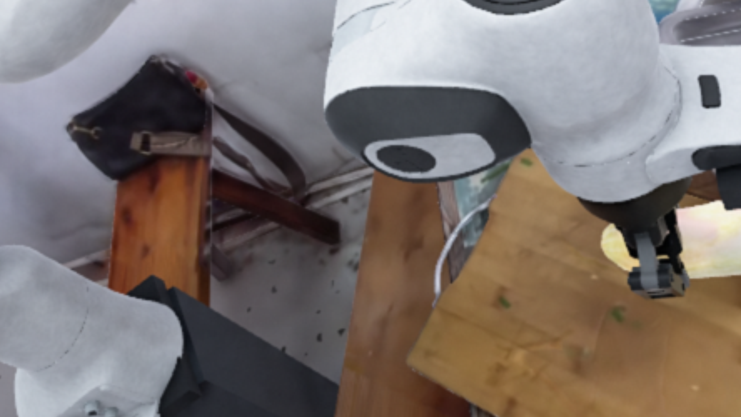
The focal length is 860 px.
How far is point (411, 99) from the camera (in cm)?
42.8
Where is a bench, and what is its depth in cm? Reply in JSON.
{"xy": [184, 179], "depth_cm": 153.5}
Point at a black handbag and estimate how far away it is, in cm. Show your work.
Position in the image: (124, 130)
Edge pixels: (90, 163), (200, 76)
Size in pixels = sqrt((200 - 90)^2 + (163 - 76)^2) = 140 px
Actual size: about 27.3 cm
Depth = focal length * actual size / size in pixels = 860 * 27.3 / 140 = 167.7 cm
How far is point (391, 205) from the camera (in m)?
1.302
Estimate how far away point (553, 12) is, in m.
0.371
